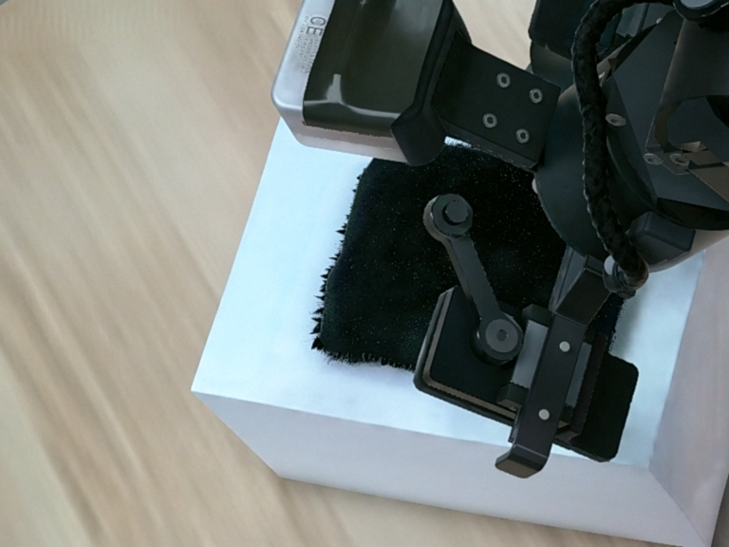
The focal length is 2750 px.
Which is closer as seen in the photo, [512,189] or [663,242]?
[663,242]

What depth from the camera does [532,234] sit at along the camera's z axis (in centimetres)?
84.1

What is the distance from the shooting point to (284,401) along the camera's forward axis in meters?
0.857

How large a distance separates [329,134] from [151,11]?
31.9 cm

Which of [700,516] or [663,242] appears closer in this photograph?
[663,242]

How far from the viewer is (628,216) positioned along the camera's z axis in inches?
27.87

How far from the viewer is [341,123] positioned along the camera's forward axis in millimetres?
722

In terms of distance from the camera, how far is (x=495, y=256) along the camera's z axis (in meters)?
0.842

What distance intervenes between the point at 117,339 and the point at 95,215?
0.175 ft

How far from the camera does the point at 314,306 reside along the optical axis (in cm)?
86.9

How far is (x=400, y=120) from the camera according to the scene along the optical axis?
2.350 feet

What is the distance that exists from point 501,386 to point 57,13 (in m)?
0.368

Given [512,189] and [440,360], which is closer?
[440,360]

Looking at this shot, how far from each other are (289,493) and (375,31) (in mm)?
249

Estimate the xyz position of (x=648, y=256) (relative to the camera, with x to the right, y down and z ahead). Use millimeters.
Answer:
(73, -4, 711)

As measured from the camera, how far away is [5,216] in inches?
40.17

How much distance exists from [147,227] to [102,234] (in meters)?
0.018

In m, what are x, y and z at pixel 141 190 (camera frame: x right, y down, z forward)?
(-0.081, -0.030, 1.006)

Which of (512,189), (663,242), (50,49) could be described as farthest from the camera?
(50,49)

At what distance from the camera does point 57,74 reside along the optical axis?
3.417 ft

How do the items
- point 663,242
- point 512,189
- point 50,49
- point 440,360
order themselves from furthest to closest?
point 50,49 → point 512,189 → point 440,360 → point 663,242

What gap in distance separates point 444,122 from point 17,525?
0.987 ft

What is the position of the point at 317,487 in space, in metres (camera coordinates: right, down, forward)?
(-0.016, 0.072, 0.929)
